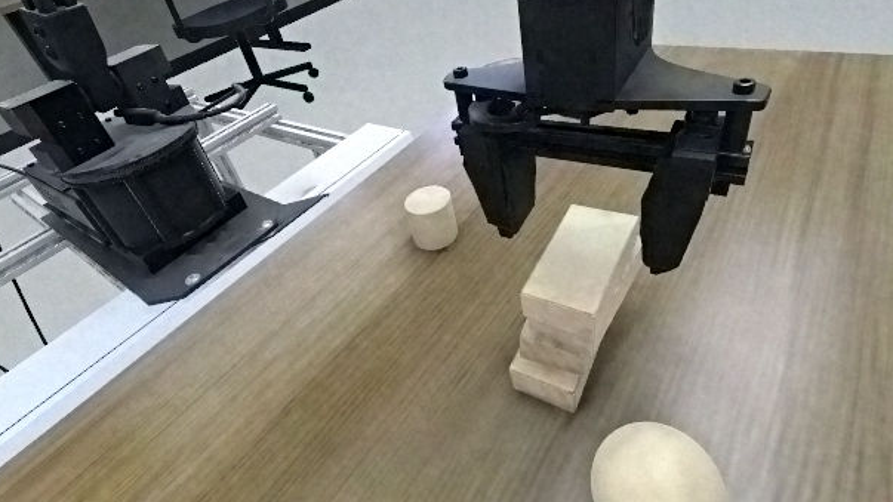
Operator: Before I do anything, I need to know how wide the wooden block at 582,273 is.
Robot: 3.2 centimetres
Operator: closer one? the long wooden block at 535,382 / the wooden cylinder at 428,200
Robot: the long wooden block
Operator: How far are the wooden cylinder at 428,200 and the long wooden block at 535,382 from each other?
Robot: 13.1 centimetres
